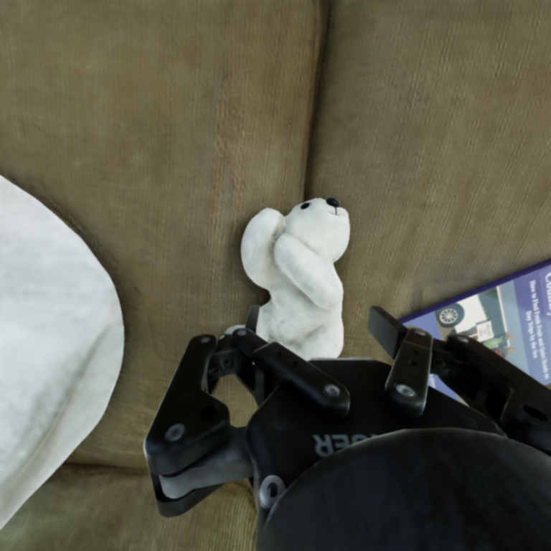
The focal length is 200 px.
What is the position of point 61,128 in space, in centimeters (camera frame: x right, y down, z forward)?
(-20.1, -13.9, 18.9)

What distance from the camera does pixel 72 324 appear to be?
0.458ft

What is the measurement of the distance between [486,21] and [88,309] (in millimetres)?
417

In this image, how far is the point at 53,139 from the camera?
0.190 metres

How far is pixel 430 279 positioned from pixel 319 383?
0.228 metres

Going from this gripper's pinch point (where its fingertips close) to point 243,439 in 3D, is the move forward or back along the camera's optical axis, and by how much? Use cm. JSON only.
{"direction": "back", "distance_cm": 10.5}

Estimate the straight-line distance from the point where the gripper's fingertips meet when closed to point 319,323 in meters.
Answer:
0.021

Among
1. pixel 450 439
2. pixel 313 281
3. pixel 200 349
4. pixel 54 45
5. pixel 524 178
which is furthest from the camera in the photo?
pixel 524 178

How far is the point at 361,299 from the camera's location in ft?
0.758

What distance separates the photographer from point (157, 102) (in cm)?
18.8

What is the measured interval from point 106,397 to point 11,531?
0.581ft

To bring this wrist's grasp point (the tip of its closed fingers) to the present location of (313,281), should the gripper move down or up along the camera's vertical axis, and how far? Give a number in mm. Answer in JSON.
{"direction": "up", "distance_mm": 25}

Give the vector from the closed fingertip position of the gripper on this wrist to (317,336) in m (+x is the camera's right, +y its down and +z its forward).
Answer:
(0.009, 0.027, 0.016)

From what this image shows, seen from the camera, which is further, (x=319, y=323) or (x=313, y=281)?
(x=319, y=323)

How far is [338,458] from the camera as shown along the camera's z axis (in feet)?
0.125

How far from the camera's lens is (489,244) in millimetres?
221

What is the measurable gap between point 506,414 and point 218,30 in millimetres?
321

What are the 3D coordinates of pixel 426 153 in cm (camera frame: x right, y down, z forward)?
(15.0, -12.1, 19.9)

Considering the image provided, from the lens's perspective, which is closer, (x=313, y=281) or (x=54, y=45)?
(x=313, y=281)

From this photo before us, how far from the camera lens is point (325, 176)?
0.724ft

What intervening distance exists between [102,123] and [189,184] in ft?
0.314

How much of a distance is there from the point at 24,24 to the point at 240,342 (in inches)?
13.12

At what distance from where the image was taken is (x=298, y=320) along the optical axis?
0.601 feet

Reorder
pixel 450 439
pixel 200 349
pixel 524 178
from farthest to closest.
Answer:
pixel 524 178
pixel 200 349
pixel 450 439

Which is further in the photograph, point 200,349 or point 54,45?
point 54,45

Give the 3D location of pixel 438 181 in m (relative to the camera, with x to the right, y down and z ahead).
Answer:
(0.166, -0.095, 0.204)

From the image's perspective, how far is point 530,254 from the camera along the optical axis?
225 millimetres
